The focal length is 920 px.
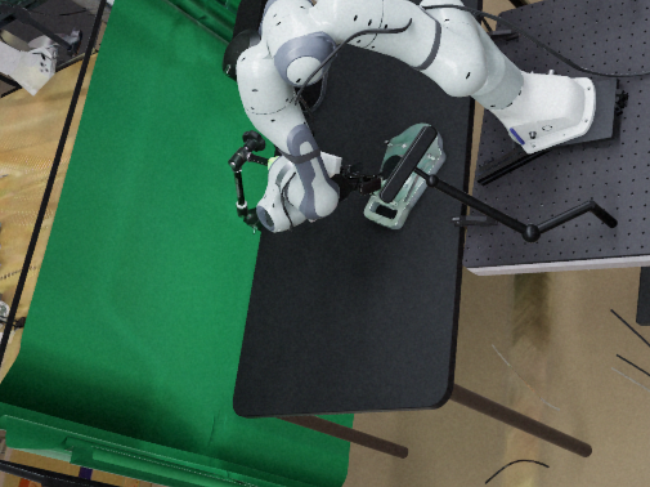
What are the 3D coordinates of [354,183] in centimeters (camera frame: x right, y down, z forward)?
(7.1, -14.3, 220.1)

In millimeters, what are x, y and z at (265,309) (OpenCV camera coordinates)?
(-162, 181, 2528)

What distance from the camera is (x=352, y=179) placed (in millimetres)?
2219

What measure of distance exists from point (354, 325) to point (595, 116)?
0.76 metres

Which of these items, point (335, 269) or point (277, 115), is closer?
point (277, 115)

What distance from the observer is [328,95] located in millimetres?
2684

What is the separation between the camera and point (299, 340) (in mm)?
2397

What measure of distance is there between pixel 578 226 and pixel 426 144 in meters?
0.41

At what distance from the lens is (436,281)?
2.16 metres

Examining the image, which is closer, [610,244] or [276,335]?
[610,244]

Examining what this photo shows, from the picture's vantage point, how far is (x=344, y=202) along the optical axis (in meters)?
2.47

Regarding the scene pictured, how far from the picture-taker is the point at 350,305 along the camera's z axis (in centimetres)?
231.9

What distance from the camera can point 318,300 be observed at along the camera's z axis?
7.883ft

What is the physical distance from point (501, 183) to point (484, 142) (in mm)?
133

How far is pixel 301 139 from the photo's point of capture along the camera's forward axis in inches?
74.45

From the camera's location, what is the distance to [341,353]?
2280mm

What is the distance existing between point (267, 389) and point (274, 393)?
0.108 feet

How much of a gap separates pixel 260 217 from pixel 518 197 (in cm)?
58.7

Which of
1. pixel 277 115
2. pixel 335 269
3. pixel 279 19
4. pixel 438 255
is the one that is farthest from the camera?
pixel 335 269

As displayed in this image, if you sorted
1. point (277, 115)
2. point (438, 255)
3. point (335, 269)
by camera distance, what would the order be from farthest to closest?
point (335, 269) > point (438, 255) > point (277, 115)

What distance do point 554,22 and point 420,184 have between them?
503 millimetres

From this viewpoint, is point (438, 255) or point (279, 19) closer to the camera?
point (279, 19)

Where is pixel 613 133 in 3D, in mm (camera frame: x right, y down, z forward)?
(612, -233, 1943)
